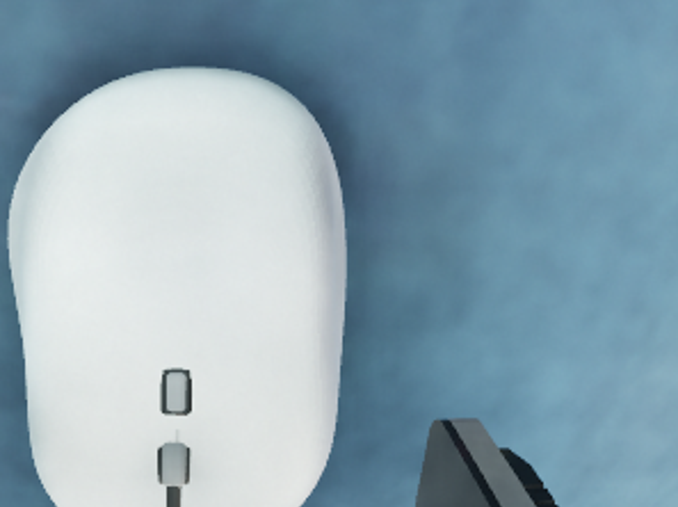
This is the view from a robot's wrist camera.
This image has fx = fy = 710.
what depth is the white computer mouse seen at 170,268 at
0.099 m
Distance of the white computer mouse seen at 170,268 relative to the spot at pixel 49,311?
0.021 m
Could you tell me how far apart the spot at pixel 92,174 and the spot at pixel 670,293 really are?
0.131 m
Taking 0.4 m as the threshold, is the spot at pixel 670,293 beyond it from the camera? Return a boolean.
false
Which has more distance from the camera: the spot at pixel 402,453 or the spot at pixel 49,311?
the spot at pixel 402,453
